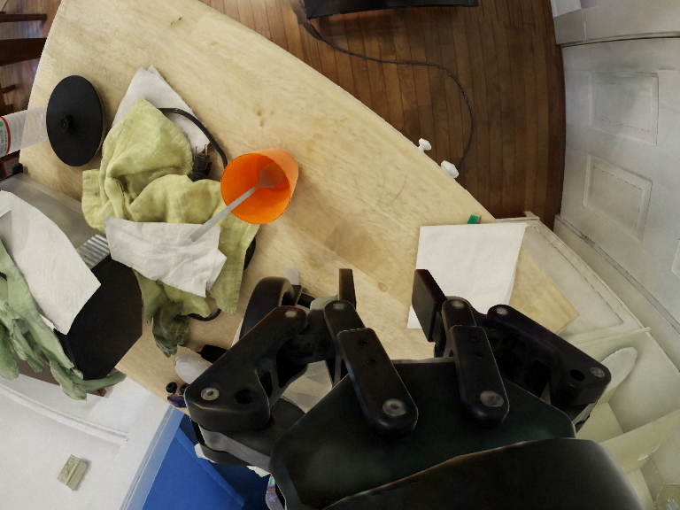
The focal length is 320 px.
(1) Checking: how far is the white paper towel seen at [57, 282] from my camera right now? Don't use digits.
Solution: Twenty-six centimetres
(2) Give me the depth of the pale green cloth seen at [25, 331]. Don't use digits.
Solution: Twenty-nine centimetres
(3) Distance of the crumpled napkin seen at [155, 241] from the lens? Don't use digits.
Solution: Thirty-five centimetres
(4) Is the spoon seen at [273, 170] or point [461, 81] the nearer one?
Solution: The spoon seen at [273, 170]
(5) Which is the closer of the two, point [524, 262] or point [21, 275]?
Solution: Point [21, 275]
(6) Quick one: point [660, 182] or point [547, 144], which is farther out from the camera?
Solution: Point [547, 144]
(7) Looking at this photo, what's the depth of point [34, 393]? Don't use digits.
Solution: One hundred two centimetres
